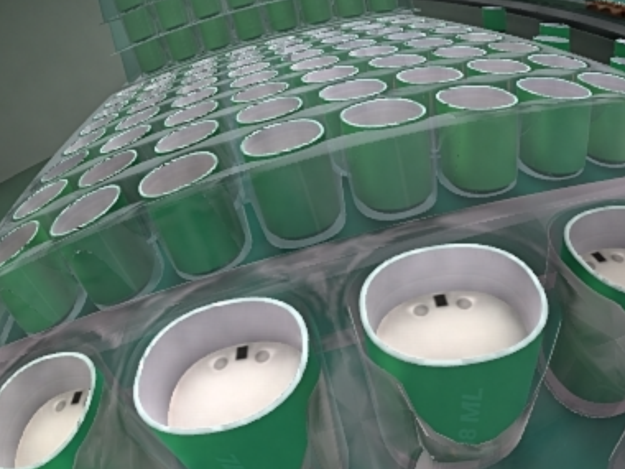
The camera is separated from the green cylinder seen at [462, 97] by 16.3 cm.
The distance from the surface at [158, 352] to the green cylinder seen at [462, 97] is 14.5 cm.
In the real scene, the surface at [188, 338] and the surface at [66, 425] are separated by 3.4 cm, point to point.
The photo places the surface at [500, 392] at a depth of 6.0 cm.
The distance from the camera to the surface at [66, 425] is 7.5 cm.
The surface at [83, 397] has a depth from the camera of 8.1 cm.
